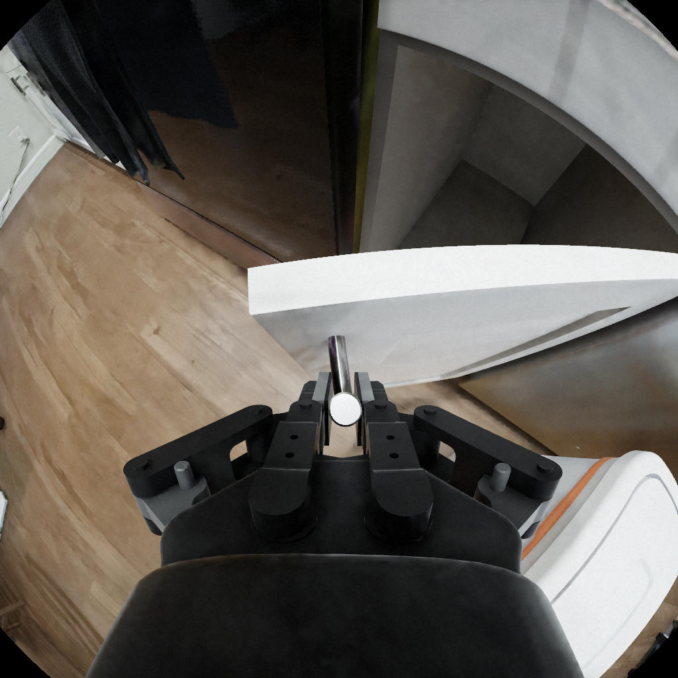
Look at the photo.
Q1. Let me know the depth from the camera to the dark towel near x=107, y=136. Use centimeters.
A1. Close to 25.9 cm.

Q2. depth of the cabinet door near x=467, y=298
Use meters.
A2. I'd say 0.096 m.

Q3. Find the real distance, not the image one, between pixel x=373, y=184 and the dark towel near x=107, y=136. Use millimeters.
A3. They're about 361 mm apart.

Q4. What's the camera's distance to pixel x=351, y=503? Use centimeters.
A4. Maybe 6.5 cm.

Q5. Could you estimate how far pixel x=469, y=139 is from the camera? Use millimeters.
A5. Its depth is about 693 mm.

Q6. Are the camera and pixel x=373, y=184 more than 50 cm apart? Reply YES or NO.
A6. NO

